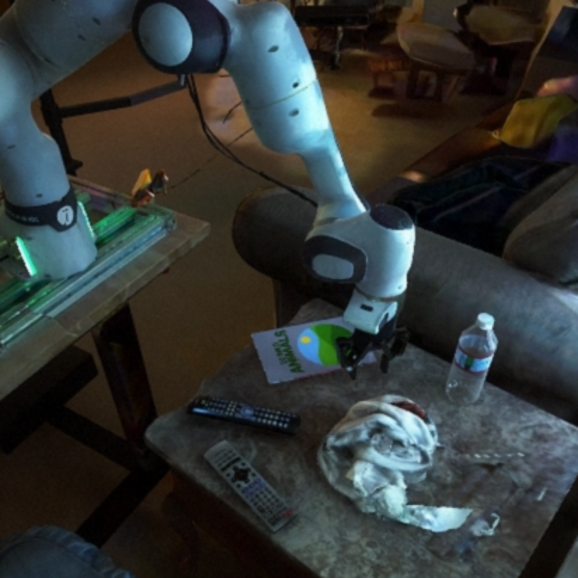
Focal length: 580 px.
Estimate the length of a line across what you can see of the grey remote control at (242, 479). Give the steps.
Real size ≈ 18.8 cm
Opposite edges: (211, 447), (286, 524)
Apparent size = √((286 - 211)² + (524 - 447)²) = 107 px
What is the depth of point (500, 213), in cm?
138.4
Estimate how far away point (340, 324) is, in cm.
125.4
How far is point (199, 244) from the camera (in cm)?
252.0
